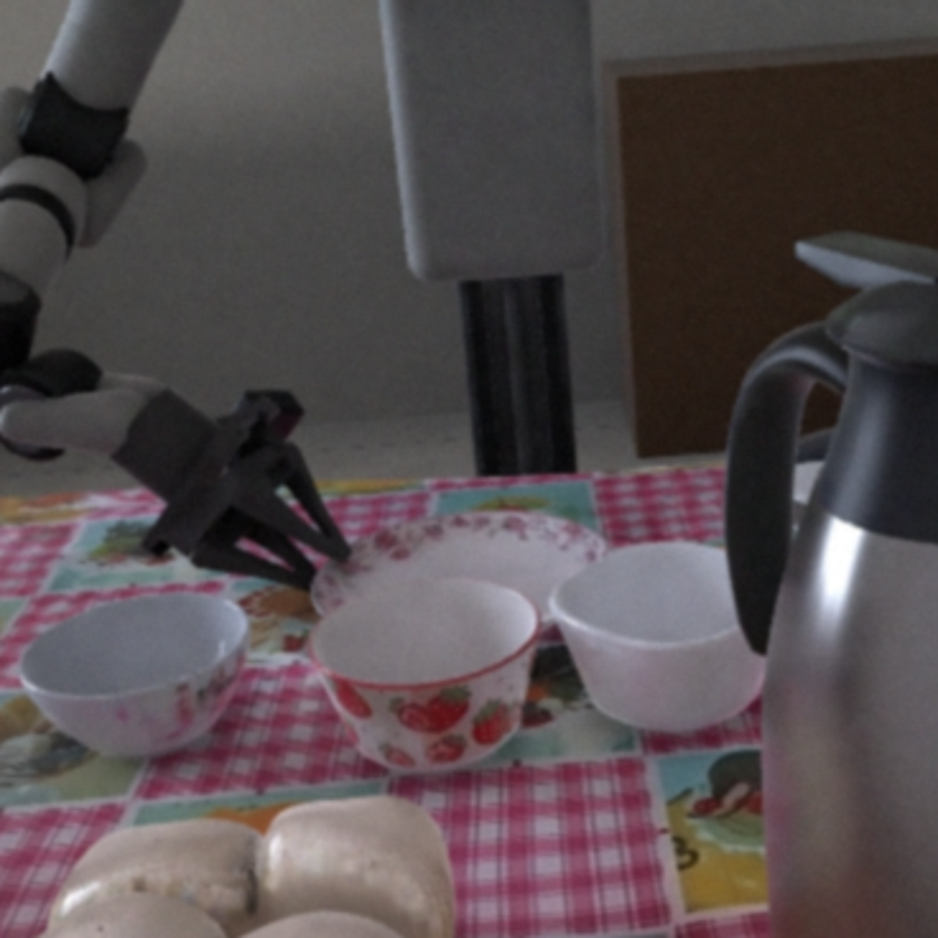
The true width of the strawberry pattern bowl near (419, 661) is 0.10 metres.
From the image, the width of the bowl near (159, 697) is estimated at 0.10 metres.
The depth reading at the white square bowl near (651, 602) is 0.76 metres.
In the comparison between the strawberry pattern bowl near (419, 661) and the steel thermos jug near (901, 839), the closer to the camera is the steel thermos jug.
